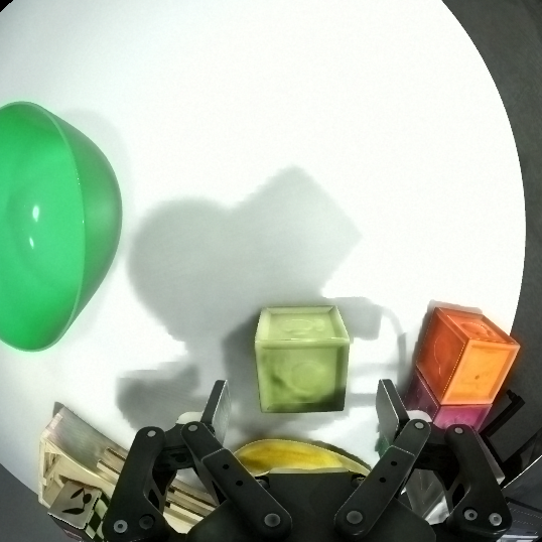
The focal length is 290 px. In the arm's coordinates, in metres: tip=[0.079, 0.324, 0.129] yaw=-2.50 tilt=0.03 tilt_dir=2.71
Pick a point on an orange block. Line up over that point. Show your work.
Orange block: pixel (458, 349)
Spot straight below the gripper: (301, 343)
Error right in the image ≈ 0.106 m
Error up in the image ≈ 0.015 m (measured parallel to the ground, though from here the point appears below the landing spot)
Image right, in the arm's axes = (cos(yaw), sin(yaw)) = (cos(-2.50), sin(-2.50)) = (-0.801, -0.598)
Image up, in the arm's axes = (-sin(yaw), cos(yaw)) = (0.598, -0.801)
Move = error right × image right + error up × image up = 0.106 × (-0.801, -0.598) + 0.015 × (0.598, -0.801) = (-0.076, -0.075) m
Target = tip + move = (0.079, 0.324) + (-0.076, -0.075) = (0.003, 0.249) m
Length of the move = √((-0.076)² + (-0.075)²) = 0.107 m
Lined up already (within 0.02 m)? 0.107 ≥ 0.02, so no
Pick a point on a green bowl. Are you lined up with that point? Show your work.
Green bowl: pixel (12, 197)
Spot straight below the gripper: (301, 343)
Error right in the image ≈ -0.229 m
Error up in the image ≈ 0.136 m
Image right, in the arm's axes = (cos(yaw), sin(yaw)) = (cos(-2.50), sin(-2.50)) = (-0.801, -0.598)
Image up, in the arm's axes = (-sin(yaw), cos(yaw)) = (0.598, -0.801)
Move = error right × image right + error up × image up = -0.229 × (-0.801, -0.598) + 0.136 × (0.598, -0.801) = (0.265, 0.028) m
Target = tip + move = (0.079, 0.324) + (0.265, 0.028) = (0.344, 0.352) m
Length of the move = √(0.265² + 0.028²) = 0.266 m
Lined up (within 0.02 m)? 0.266 ≥ 0.02, so no
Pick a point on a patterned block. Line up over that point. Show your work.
Patterned block: pixel (77, 502)
Spot straight below the gripper: (301, 343)
Error right in the image ≈ -0.323 m
Error up in the image ≈ -0.255 m
Image right, in the arm's axes = (cos(yaw), sin(yaw)) = (cos(-2.50), sin(-2.50)) = (-0.801, -0.598)
Image up, in the arm's axes = (-sin(yaw), cos(yaw)) = (0.598, -0.801)
Move = error right × image right + error up × image up = -0.323 × (-0.801, -0.598) + (-0.255) × (0.598, -0.801) = (0.106, 0.397) m
Target = tip + move = (0.079, 0.324) + (0.106, 0.397) = (0.185, 0.721) m
Length of the move = √(0.106² + 0.397²) = 0.411 m
Lined up already (within 0.02 m)? 0.411 ≥ 0.02, so no
